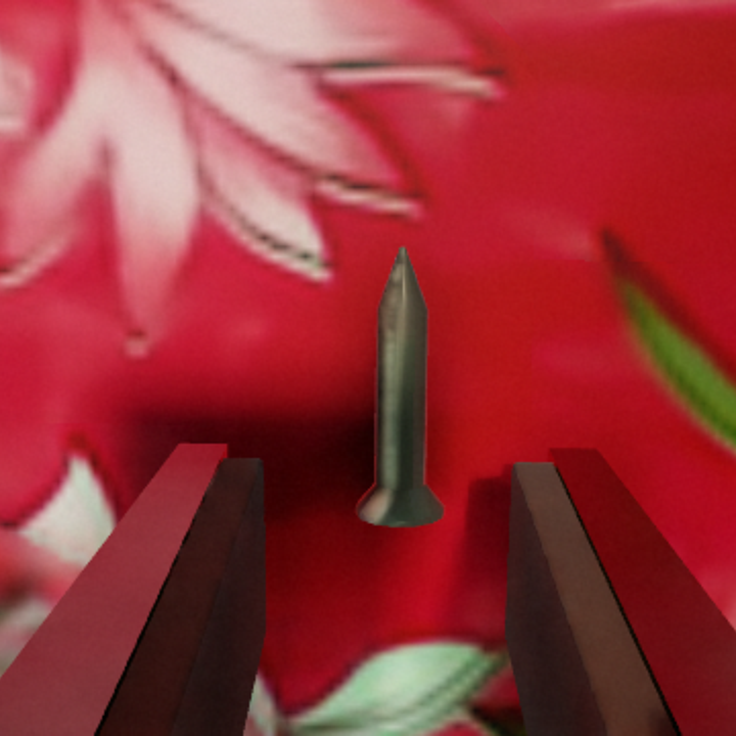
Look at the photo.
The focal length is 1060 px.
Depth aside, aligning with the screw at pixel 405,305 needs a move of 2 mm to the right and 17 mm up.
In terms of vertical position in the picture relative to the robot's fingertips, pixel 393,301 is further up.
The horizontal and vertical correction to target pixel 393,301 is 1 mm to the right and 17 mm up.
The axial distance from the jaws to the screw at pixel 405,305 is 12 mm.
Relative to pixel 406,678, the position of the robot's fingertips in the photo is higher.
